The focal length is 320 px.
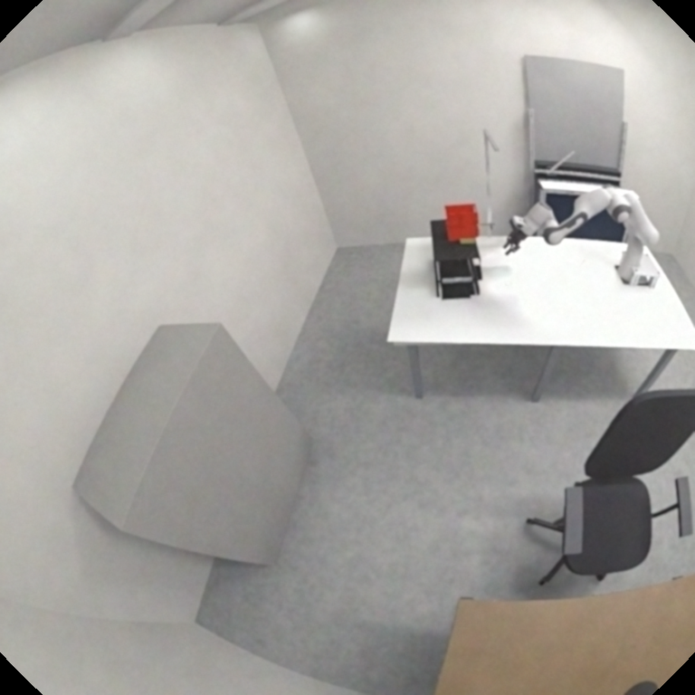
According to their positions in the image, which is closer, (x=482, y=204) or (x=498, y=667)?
(x=498, y=667)

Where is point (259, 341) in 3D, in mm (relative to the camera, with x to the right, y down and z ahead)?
(-653, -44, 2295)

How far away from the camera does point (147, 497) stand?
0.861 m

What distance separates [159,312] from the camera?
143.6cm

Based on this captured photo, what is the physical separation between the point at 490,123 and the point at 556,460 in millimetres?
2700

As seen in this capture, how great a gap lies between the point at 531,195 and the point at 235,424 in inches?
121.16

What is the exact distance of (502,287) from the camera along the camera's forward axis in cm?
159.1

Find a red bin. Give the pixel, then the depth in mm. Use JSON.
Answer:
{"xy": [456, 219], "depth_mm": 1413}

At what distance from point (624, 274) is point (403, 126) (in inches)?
85.88

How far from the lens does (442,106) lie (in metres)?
2.113

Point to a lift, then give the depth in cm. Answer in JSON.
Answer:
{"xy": [461, 272], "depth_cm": 173.7}

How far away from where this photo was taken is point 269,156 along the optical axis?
2.231 meters

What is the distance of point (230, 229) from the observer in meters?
1.913

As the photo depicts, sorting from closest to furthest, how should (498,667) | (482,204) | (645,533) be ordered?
(498,667) < (645,533) < (482,204)

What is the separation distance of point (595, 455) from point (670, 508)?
1.886ft

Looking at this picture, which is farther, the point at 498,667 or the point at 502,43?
the point at 502,43

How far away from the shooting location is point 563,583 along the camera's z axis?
110.8cm

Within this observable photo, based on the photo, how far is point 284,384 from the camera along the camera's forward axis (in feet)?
8.315

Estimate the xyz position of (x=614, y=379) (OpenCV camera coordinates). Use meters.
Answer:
(1.937, 0.233, 1.739)
